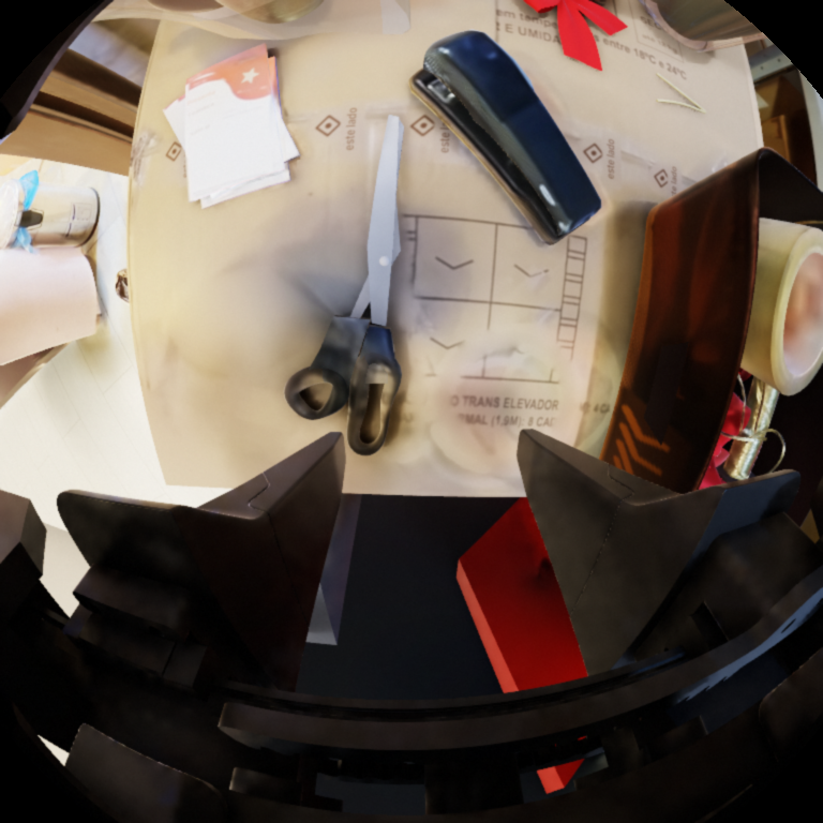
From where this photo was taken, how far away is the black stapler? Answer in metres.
0.136 m
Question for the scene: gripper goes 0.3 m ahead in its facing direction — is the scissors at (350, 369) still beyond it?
No
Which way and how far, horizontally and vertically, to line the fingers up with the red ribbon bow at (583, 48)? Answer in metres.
Right: 0.110 m, up: 0.224 m
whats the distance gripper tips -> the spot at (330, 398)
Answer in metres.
0.125 m
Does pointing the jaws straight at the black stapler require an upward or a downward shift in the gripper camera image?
Up
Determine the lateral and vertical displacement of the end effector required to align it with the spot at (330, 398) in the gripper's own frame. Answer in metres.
Left: 0.056 m, down: 0.027 m
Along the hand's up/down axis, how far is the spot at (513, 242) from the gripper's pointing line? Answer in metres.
Up: 0.069 m
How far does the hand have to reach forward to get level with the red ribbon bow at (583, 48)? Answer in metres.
0.117 m
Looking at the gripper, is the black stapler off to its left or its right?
Right
